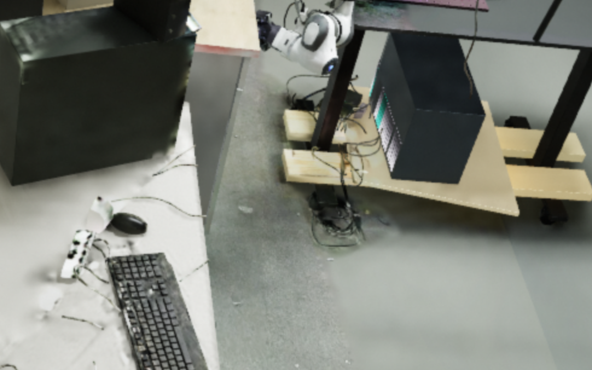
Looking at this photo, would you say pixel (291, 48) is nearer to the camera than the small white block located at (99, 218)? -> no
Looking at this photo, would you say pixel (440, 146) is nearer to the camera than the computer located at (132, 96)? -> no
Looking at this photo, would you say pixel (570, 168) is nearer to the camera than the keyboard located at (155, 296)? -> no
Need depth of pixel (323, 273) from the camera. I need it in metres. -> 4.42 metres
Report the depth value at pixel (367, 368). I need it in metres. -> 4.14 metres
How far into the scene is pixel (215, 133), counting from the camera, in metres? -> 4.00 metres
